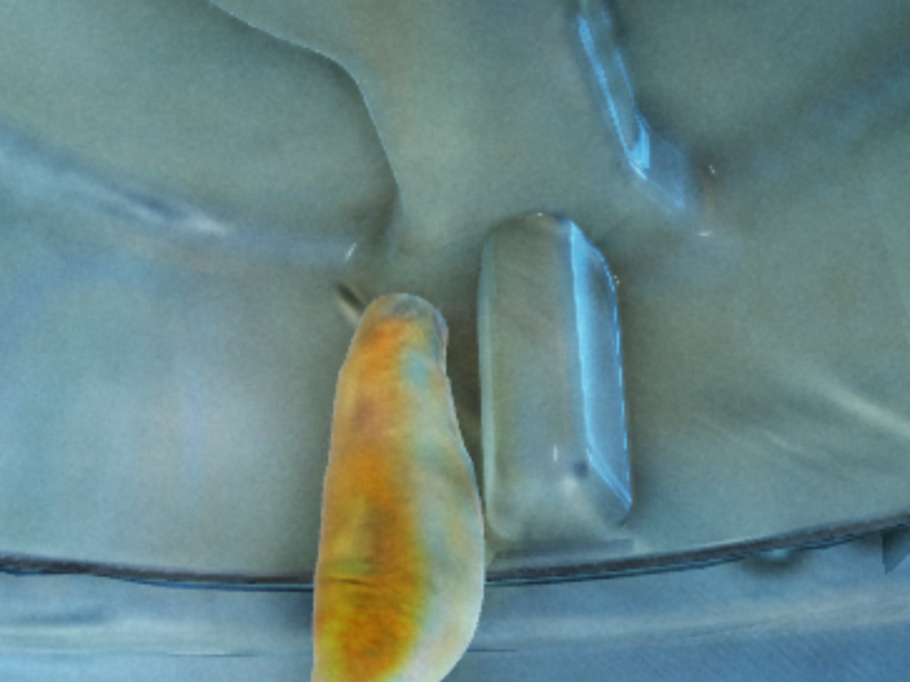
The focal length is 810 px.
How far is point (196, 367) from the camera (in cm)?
18.6
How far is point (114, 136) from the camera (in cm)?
17.4
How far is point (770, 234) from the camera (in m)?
0.175
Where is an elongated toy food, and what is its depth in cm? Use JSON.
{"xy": [377, 640], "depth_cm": 14.2}
